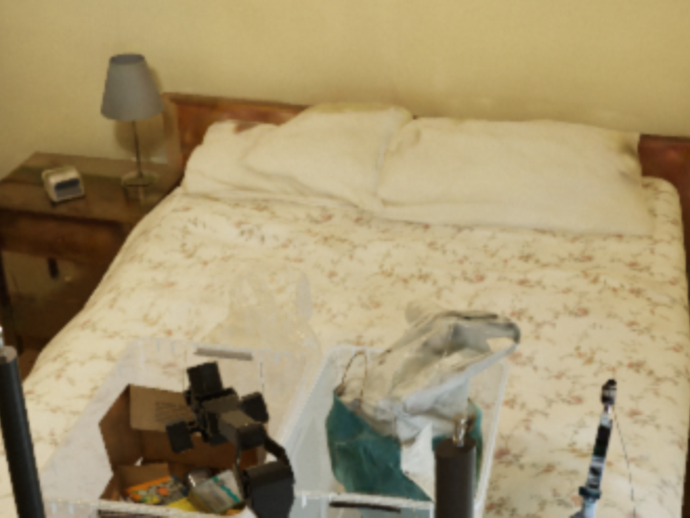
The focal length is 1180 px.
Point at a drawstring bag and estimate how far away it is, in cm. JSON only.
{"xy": [437, 378], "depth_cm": 221.3}
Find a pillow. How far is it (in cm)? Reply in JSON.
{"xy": [309, 156], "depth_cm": 362.9}
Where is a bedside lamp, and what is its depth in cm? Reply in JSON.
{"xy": [126, 95], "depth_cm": 387.7}
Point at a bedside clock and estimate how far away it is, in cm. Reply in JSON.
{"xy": [68, 179], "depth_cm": 394.3}
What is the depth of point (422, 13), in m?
3.86
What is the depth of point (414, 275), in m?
3.27
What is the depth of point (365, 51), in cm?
394.6
